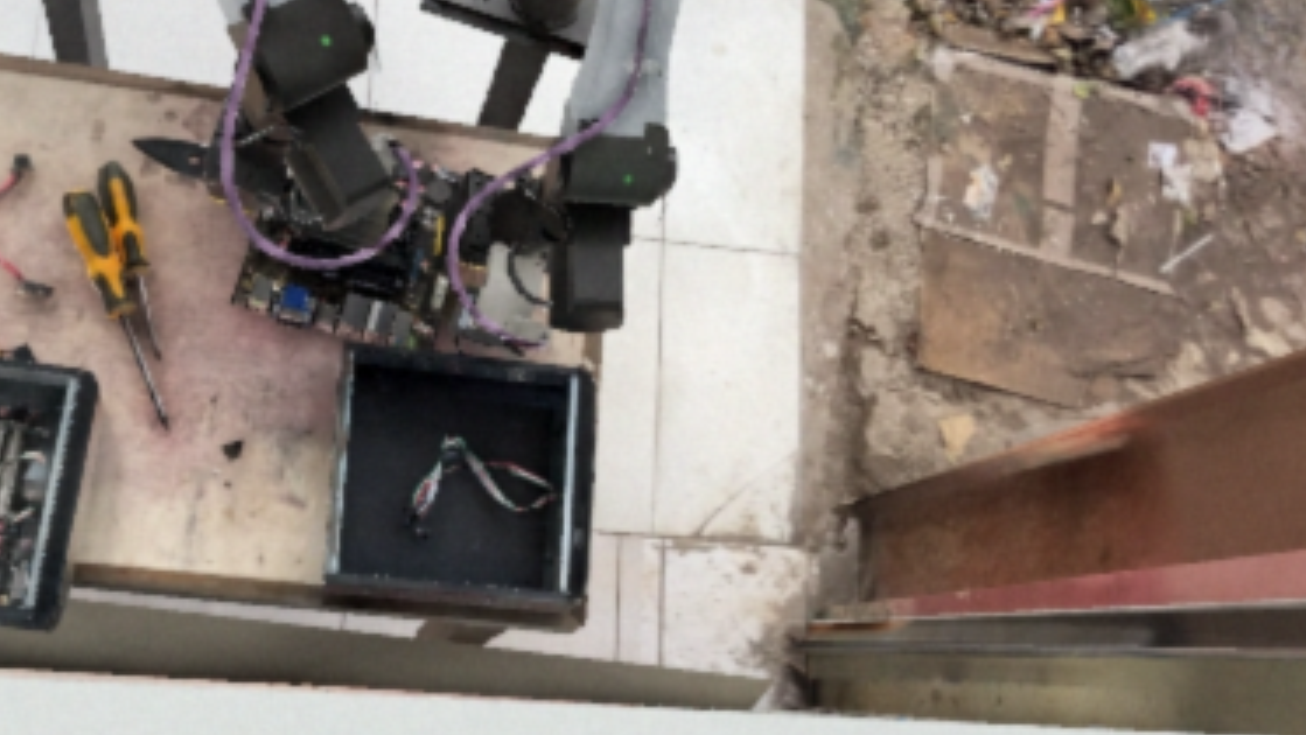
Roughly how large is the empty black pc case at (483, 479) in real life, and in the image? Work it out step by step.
True span: about 20.4 cm
Opposite edges: (333, 466), (595, 489)
Apparent span = sqrt((595 - 333)^2 + (489 - 466)^2) = 263 px
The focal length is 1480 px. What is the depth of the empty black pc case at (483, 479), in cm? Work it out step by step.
Depth = focal length * true span / apparent span = 1480 * 20.4 / 263 = 114.8 cm
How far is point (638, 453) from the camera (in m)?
1.922
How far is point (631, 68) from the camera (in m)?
0.967
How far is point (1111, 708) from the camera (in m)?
1.272
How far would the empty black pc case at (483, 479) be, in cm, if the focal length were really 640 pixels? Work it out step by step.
Depth = focal length * true span / apparent span = 640 * 20.4 / 263 = 49.6 cm
